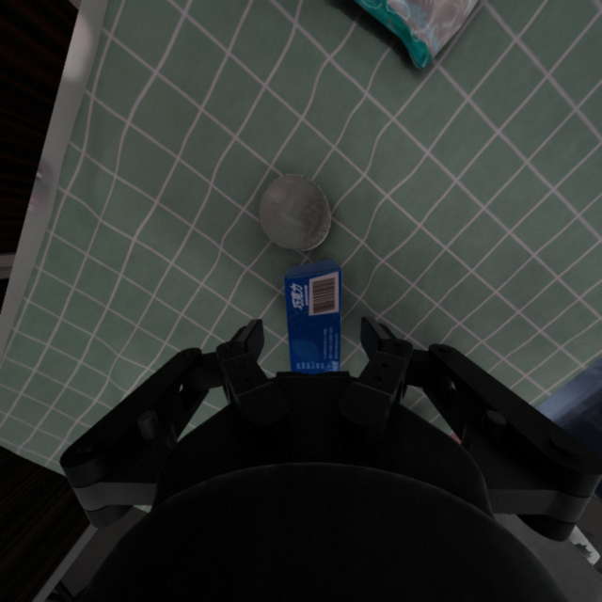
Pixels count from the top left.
The vector from the small round jar at 300,224 to the blue cookie box at 304,321 has a length of 86 mm.
The vector from the spot at 374,338 to the spot at 545,333 has a length of 277 mm.
The vector from the spot at 170,102 to the spot at 421,253 has a length of 286 mm.
The vector from the spot at 243,70 to the spot at 567,78 has a length of 280 mm.
The range from the camera to the blue cookie box at 304,321 is 184 mm.
Between the small round jar at 300,224 and the spot at 545,333, the one that lies farther from the camera is the spot at 545,333.
Of the spot at 374,338 and the spot at 170,102, the one in front from the camera's view is the spot at 374,338.
